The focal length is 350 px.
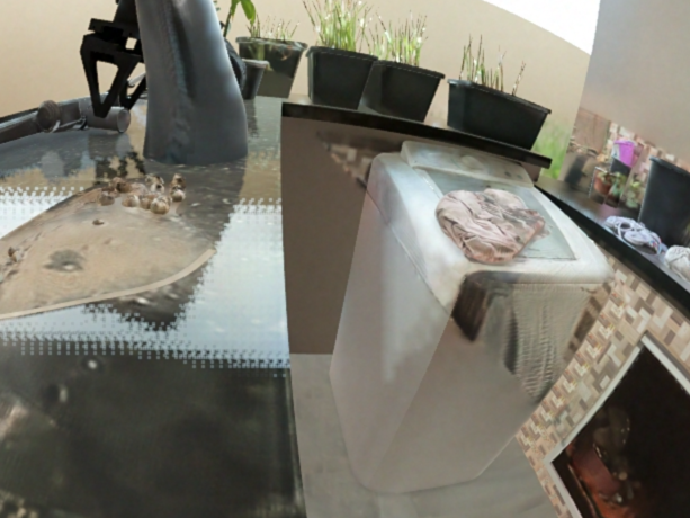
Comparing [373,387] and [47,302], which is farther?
[373,387]

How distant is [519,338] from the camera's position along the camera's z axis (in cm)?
61.2

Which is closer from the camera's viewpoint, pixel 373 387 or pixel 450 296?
pixel 450 296

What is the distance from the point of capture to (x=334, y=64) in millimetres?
816

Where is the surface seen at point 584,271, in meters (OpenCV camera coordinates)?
(0.495, 0.028, 0.610)

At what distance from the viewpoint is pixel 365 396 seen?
907 mm

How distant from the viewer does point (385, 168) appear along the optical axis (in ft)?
2.837

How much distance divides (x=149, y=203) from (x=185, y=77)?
4.21 inches

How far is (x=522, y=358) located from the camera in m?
0.650

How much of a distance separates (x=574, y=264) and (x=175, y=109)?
2.415 feet

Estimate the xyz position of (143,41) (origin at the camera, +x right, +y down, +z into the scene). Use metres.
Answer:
(-0.150, -0.161, 0.196)

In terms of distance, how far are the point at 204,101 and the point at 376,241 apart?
0.695 m

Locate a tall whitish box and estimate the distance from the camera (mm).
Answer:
(433, 381), 661 mm

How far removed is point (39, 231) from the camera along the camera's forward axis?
122 mm

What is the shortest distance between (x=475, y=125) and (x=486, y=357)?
676 mm

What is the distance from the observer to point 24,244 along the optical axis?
0.110 meters

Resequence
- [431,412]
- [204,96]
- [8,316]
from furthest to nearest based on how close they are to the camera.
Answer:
[431,412] > [204,96] > [8,316]

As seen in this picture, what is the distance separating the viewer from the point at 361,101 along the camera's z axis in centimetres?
118.0

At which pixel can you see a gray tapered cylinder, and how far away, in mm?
(197,59), 202 mm
